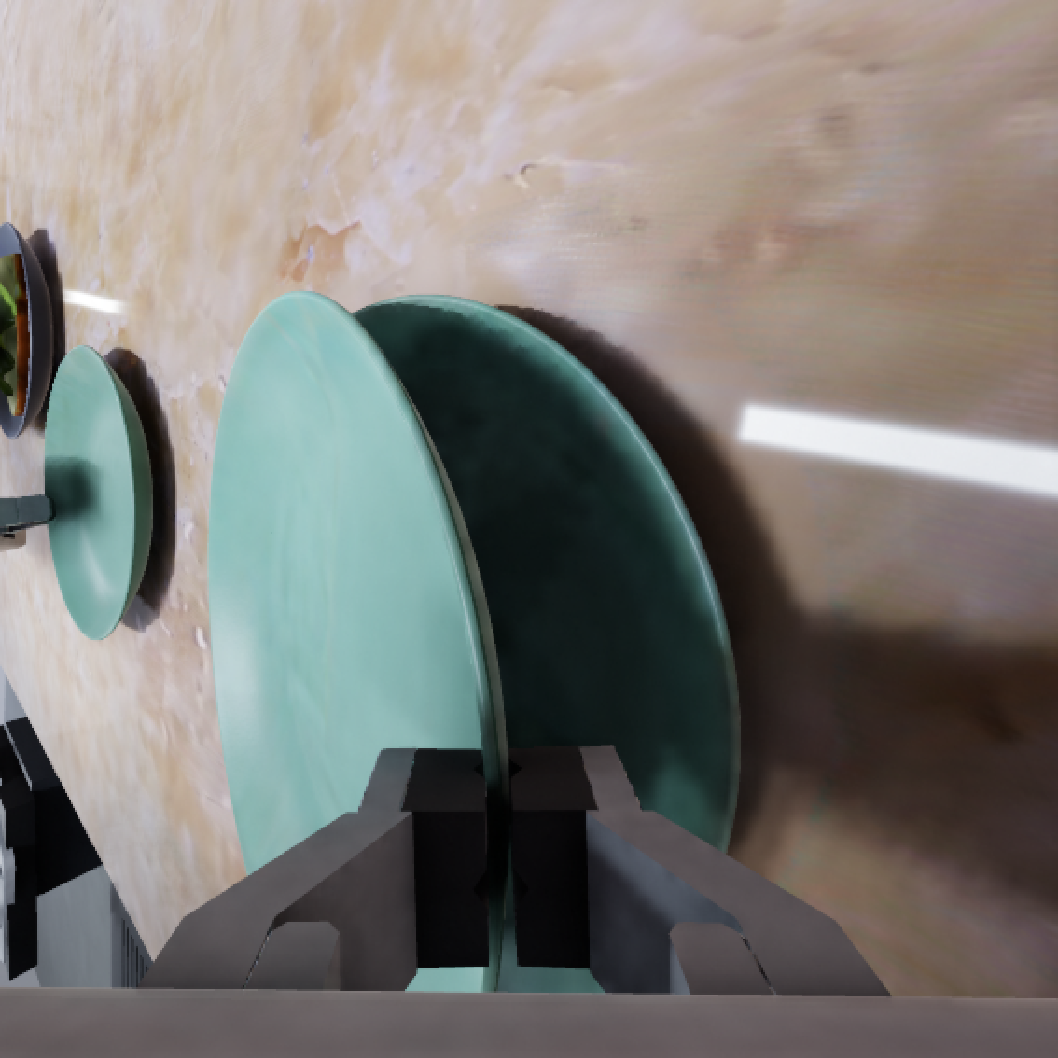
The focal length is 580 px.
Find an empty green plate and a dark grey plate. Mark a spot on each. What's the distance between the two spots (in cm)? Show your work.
Empty green plate: at (94, 417), depth ≈ 38.9 cm
Dark grey plate: at (40, 321), depth ≈ 43.7 cm
Gap across the image ≈ 10.3 cm
Depth gap = 43.7 - 38.9 = 4.8 cm
Distance = √(gap across the image² + depth gap²) = √(10.3² + 4.8²) = 11.4 cm
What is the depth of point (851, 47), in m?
0.101
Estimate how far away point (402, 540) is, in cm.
12.9
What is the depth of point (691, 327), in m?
0.122
